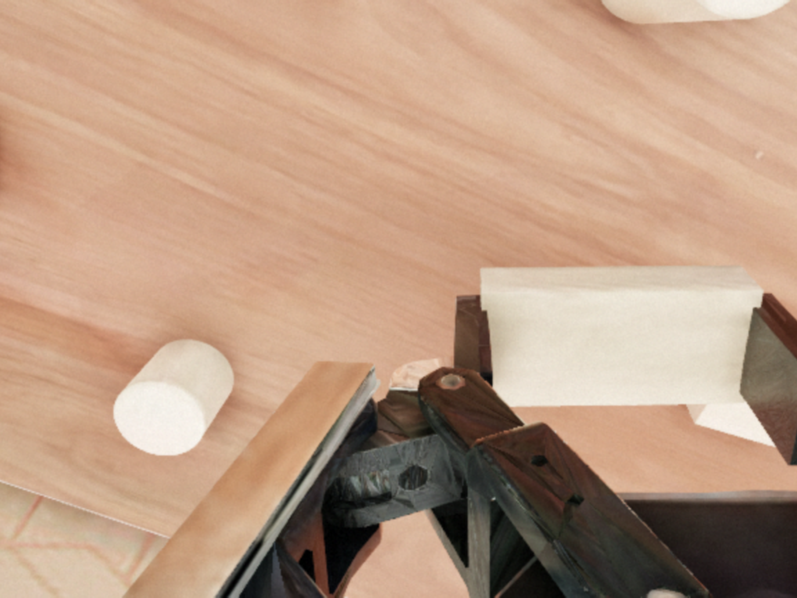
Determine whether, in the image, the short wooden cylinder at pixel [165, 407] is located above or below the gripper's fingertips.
below
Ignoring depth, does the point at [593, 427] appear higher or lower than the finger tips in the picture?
lower
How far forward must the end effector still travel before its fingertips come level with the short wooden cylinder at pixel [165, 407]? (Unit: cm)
4.4
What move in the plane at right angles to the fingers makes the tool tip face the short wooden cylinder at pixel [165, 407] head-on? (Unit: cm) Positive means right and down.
[-13.1, 5.1]
